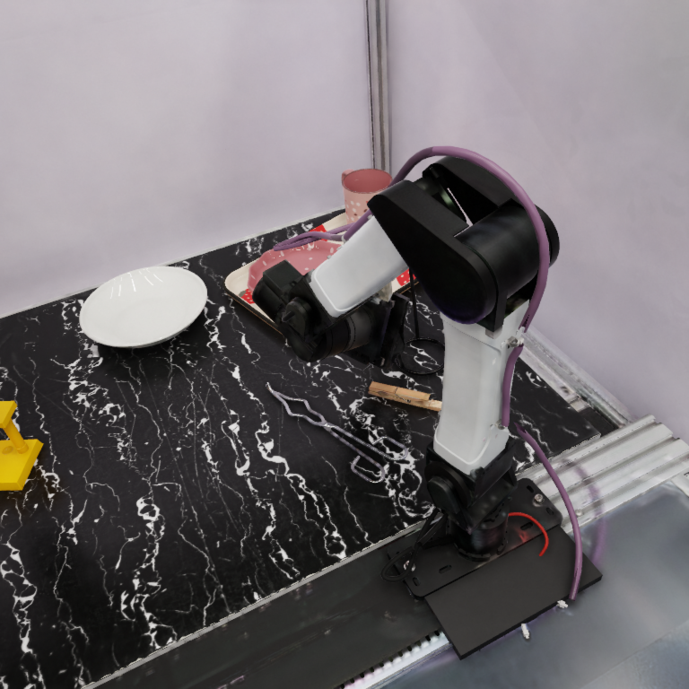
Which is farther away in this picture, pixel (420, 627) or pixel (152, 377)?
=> Pixel (152, 377).
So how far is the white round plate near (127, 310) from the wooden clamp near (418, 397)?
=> 53.7 cm.
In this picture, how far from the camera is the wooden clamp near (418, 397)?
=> 90.7 cm.
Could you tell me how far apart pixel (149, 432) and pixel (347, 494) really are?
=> 30.3 cm.
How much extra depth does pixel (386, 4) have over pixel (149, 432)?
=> 24.7 cm.
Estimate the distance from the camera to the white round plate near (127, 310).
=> 111.9 cm.
